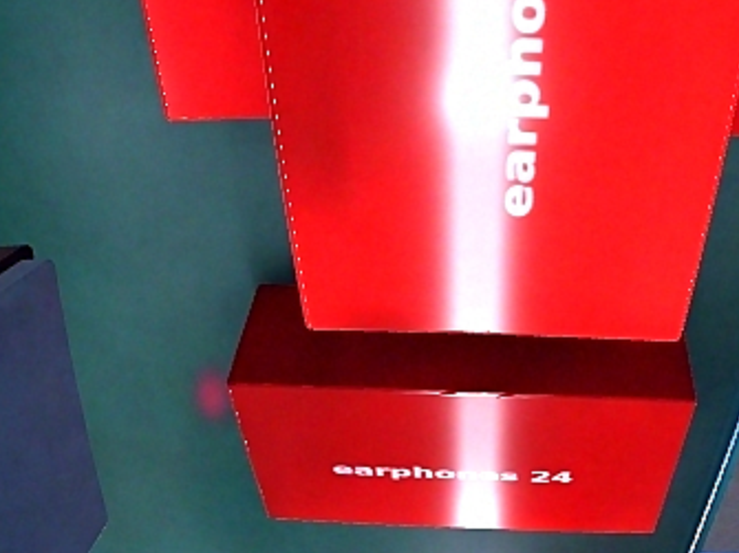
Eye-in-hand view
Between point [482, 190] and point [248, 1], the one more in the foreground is point [482, 190].
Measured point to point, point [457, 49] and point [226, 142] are 0.121m apart.
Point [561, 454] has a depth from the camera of 0.218m.
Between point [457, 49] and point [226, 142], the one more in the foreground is point [457, 49].
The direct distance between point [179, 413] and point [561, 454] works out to 0.140m.
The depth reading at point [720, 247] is 0.215m.
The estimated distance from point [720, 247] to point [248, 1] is 0.142m.
